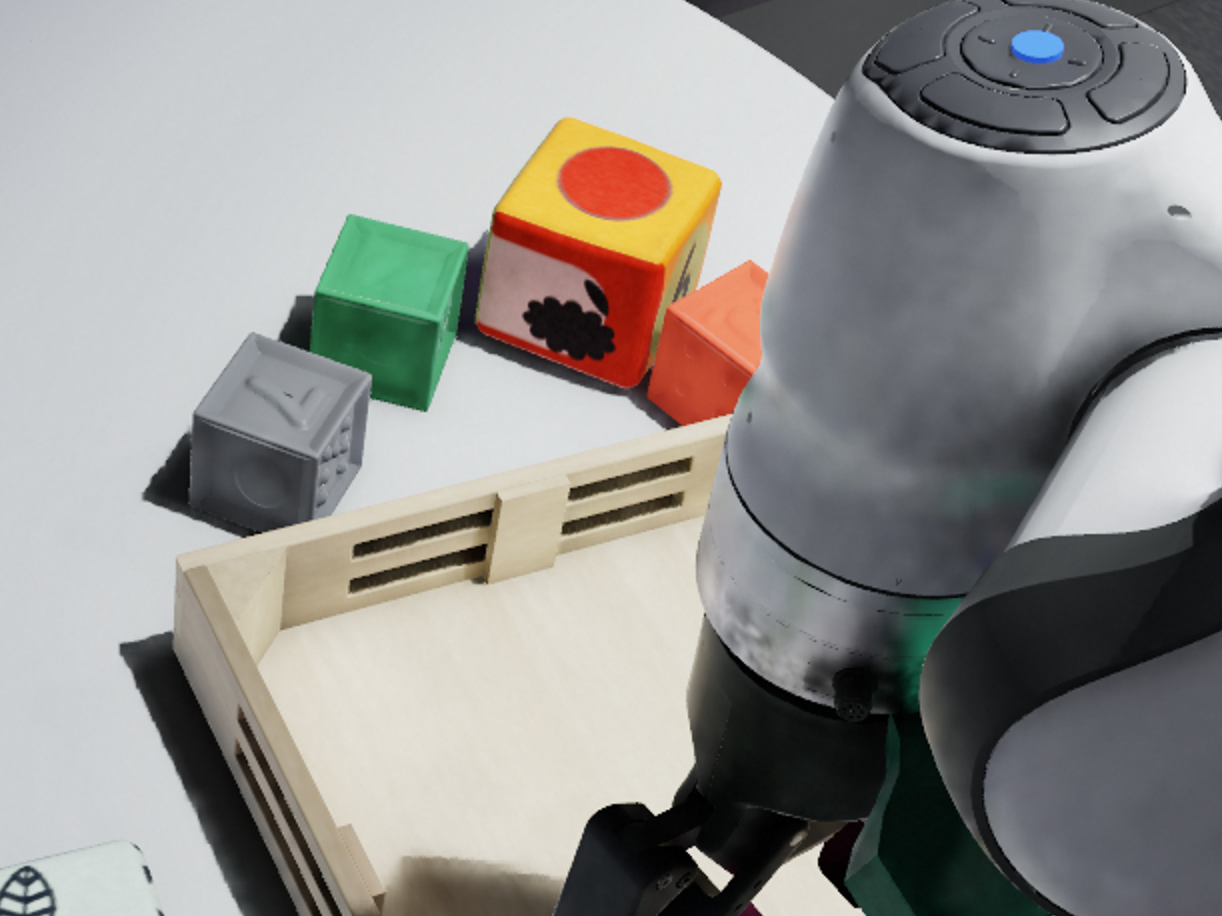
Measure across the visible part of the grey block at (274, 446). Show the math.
Physical span ~ 7.4 cm
Opposite edges: (246, 526), (308, 352)
Span in the image = sqrt((308 - 246)**2 + (526 - 352)**2) = 185 px
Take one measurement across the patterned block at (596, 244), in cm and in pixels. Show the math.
Physical span ~ 10.2 cm
Opposite edges: (552, 360), (637, 140)
Span in the image = sqrt((637 - 552)**2 + (360 - 140)**2) = 236 px
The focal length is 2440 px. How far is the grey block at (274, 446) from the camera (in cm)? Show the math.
Depth = focal length * physical span / span in the image = 2440 * 7.4 / 185 = 97.6 cm
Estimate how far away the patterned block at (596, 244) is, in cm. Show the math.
Depth = focal length * physical span / span in the image = 2440 * 10.2 / 236 = 105.5 cm
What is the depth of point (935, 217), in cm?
52.7
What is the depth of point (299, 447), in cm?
94.3
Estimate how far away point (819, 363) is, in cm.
56.5
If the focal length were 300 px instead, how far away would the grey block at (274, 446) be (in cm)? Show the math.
Depth = focal length * physical span / span in the image = 300 * 7.4 / 185 = 12.0 cm
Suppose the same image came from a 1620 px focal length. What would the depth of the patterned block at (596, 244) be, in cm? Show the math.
Depth = focal length * physical span / span in the image = 1620 * 10.2 / 236 = 70.0 cm
